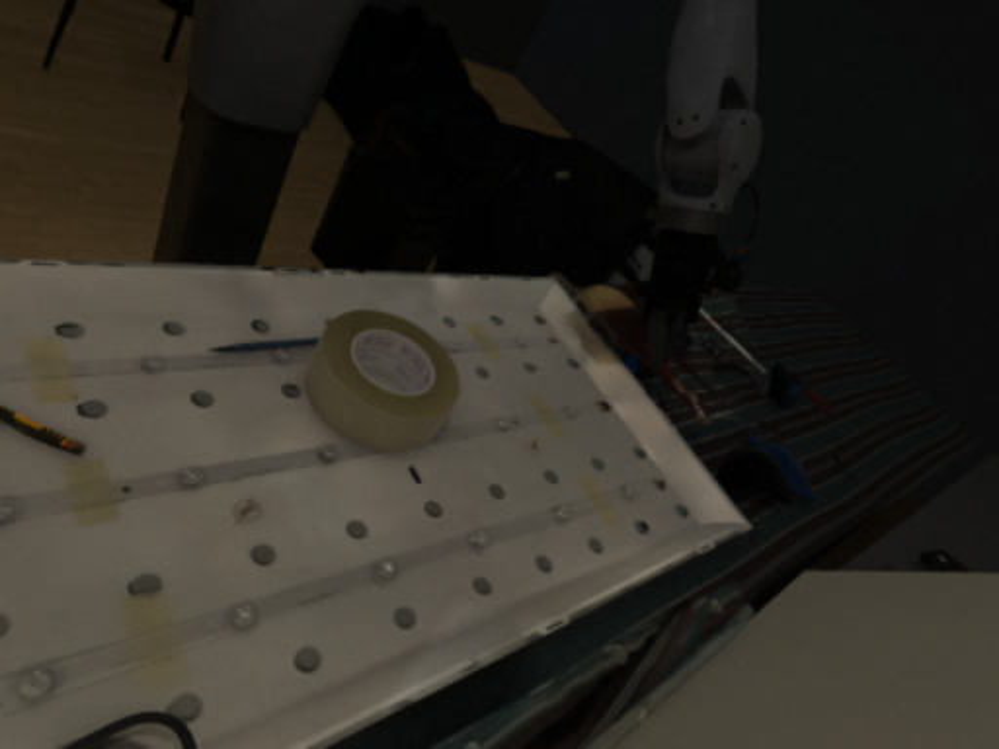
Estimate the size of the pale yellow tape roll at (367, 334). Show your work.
True span ≈ 12.6 cm
Edge pixels: (315, 349), (446, 414)
Apparent span = √((446 − 315)² + (414 − 349)²) = 146 px
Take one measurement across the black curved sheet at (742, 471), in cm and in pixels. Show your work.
True span ≈ 8.9 cm
Edge pixels: (716, 468), (782, 477)
Apparent span = √((782 − 716)² + (477 − 468)²) = 67 px
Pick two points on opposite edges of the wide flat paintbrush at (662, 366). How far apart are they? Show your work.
True span ≈ 21.2 cm
Edge pixels: (584, 288), (705, 410)
Apparent span = √((705 − 584)² + (410 − 288)²) = 172 px
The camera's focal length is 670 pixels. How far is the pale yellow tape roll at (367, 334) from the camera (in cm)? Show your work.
Depth = focal length × true span ÷ apparent span = 670 × 12.6 ÷ 146 = 57.8 cm
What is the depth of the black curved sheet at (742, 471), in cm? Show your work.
Depth = focal length × true span ÷ apparent span = 670 × 8.9 ÷ 67 = 89.0 cm
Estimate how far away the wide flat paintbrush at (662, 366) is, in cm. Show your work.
Depth = focal length × true span ÷ apparent span = 670 × 21.2 ÷ 172 = 82.6 cm
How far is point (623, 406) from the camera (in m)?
0.824
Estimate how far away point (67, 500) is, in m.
0.426
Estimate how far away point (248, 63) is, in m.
0.784
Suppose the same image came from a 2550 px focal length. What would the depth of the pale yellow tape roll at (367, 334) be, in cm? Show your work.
Depth = focal length × true span ÷ apparent span = 2550 × 12.6 ÷ 146 = 220.1 cm
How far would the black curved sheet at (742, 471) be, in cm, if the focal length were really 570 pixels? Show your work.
Depth = focal length × true span ÷ apparent span = 570 × 8.9 ÷ 67 = 75.7 cm
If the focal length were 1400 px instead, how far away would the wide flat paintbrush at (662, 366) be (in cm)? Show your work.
Depth = focal length × true span ÷ apparent span = 1400 × 21.2 ÷ 172 = 172.6 cm
